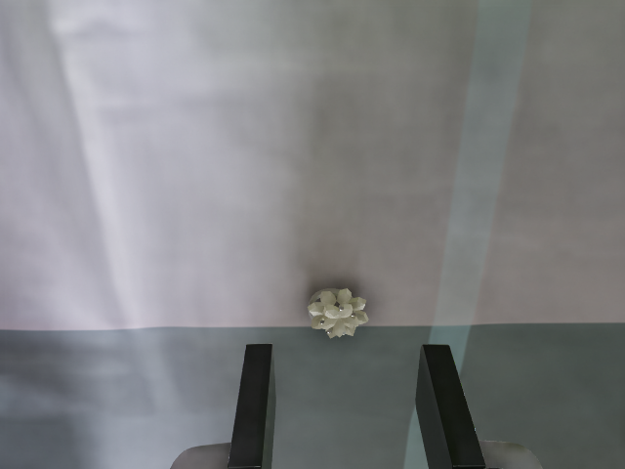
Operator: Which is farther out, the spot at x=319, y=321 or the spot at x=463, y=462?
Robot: the spot at x=319, y=321
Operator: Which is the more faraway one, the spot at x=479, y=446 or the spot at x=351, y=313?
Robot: the spot at x=351, y=313
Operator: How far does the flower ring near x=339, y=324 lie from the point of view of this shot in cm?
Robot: 19.9 centimetres
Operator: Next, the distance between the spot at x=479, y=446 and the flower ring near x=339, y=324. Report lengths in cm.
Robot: 8.3 centimetres
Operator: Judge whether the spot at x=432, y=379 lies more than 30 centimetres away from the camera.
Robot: no
